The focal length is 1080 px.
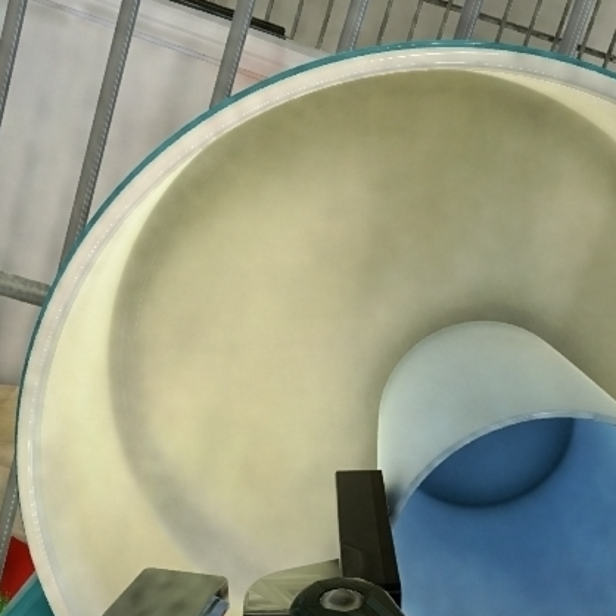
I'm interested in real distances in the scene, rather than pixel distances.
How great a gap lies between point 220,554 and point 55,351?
0.08 m

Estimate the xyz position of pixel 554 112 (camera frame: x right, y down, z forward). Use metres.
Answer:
(0.046, -0.036, 0.201)

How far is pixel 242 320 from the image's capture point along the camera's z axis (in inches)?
8.39

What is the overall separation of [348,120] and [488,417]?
0.08 metres

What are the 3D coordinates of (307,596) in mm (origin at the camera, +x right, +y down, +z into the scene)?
(0, 32, 120)

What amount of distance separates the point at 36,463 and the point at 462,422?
6.3 cm

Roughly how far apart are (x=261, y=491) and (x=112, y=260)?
0.218 feet

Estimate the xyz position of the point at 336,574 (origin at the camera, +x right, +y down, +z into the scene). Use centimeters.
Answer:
(0.4, 3.4, 13.7)

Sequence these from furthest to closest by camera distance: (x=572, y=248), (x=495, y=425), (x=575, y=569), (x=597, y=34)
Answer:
(x=597, y=34), (x=572, y=248), (x=575, y=569), (x=495, y=425)

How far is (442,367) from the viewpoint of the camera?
0.605ft

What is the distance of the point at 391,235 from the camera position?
0.21 meters

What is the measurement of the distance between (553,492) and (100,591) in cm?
9.0

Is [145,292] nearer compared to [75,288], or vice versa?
[75,288]

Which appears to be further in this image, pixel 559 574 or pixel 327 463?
pixel 327 463

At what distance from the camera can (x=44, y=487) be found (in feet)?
0.54

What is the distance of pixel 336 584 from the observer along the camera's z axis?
0.12 m

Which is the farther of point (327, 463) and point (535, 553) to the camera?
point (327, 463)

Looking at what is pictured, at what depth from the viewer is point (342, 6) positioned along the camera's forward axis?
2.919ft

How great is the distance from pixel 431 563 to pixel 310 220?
6.8 cm

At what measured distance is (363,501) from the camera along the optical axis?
0.494 feet

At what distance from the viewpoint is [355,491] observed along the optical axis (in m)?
0.15

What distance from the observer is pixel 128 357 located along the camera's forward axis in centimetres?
21.4

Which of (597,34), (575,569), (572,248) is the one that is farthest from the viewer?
(597,34)
